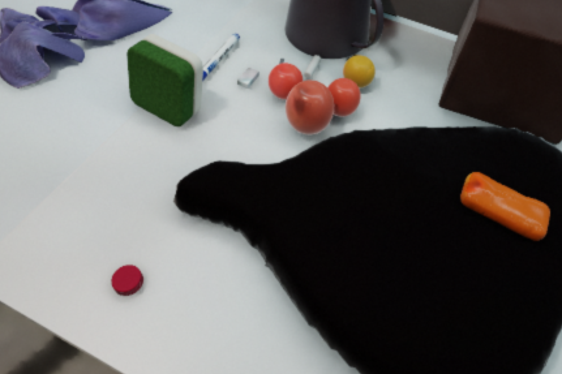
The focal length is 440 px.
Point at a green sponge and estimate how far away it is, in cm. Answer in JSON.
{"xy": [154, 77], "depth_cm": 60.5}
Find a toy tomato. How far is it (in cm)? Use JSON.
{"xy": [314, 97], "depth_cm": 59.9}
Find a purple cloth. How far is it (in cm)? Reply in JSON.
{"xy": [17, 61], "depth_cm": 64.5}
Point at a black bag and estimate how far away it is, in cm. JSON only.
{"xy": [462, 351], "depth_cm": 41.5}
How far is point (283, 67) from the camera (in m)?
0.67
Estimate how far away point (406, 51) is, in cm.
79.6
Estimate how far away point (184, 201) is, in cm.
52.3
